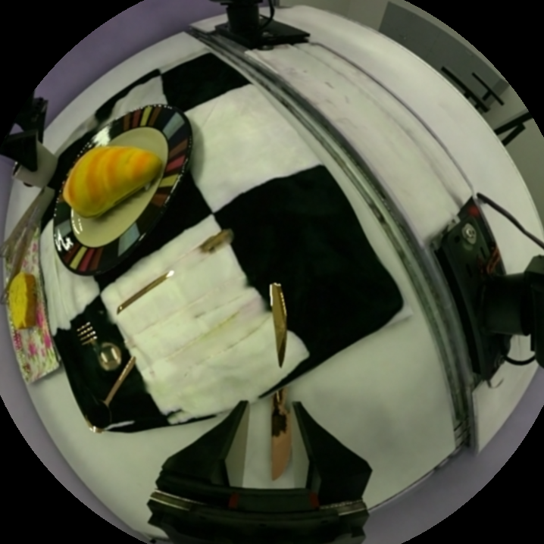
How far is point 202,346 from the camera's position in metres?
0.16

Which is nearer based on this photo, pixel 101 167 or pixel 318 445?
pixel 318 445

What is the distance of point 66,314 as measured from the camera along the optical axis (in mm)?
161

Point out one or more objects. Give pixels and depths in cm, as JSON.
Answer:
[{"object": "copper knife", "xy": [278, 430], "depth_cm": 15.1}, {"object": "yellow croissant", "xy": [89, 184], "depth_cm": 13.3}, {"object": "metal utensil", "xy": [120, 307], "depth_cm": 16.3}]

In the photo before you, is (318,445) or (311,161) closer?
(318,445)

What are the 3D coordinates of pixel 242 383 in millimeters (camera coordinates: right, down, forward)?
(-25, 94, 155)

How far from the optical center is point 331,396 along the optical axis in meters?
0.16

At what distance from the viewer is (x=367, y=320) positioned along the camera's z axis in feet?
0.49

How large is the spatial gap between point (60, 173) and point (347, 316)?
1.493 ft

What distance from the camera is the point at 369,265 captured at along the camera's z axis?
15.9cm

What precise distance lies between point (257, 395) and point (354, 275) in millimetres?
127

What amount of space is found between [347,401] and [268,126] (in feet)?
0.92

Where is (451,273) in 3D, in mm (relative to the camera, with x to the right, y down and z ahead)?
(191, 2, 163)

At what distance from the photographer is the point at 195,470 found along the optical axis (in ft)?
0.17

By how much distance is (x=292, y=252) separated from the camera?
0.16 meters

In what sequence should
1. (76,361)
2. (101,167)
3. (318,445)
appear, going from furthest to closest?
(76,361) → (101,167) → (318,445)

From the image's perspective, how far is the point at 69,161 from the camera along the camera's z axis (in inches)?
7.38

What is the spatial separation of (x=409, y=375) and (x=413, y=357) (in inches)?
0.78
